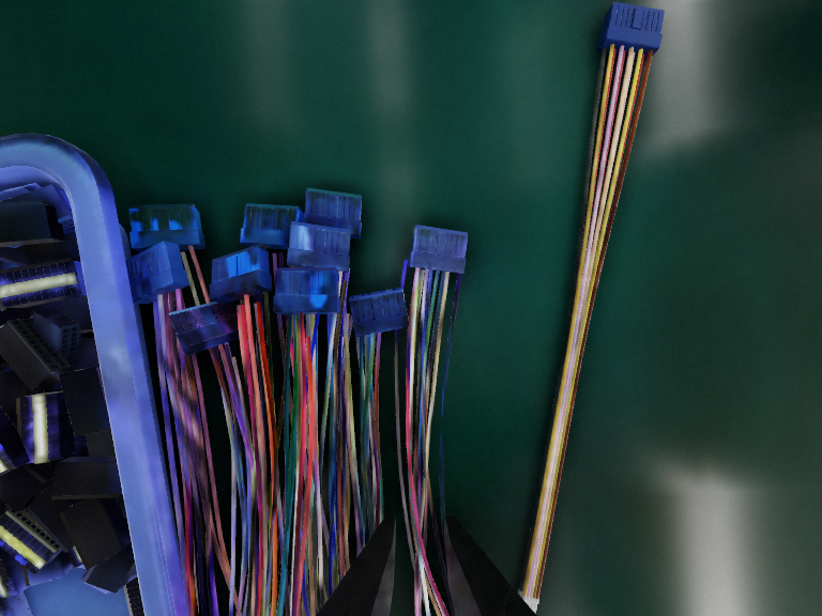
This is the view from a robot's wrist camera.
how much distance between gripper fingers and the multicoloured wire cable at x=644, y=28
=> Around 0.212 m to the multicoloured wire cable at x=644, y=28.
How should I move, left or right, to get my gripper in line with the wire harness at x=147, y=274?
=> Left!
sideways + vertical offset from gripper axis to pixel x=553, y=353
=> Adjust 0.055 m right and 0.061 m up.
In a straight line, how far is pixel x=153, y=375 from the fingertips?
=> Estimated at 0.122 m.
Exercise: find the lateral displacement from the fingertips to pixel x=558, y=375.
=> Best guess: 0.056 m right.
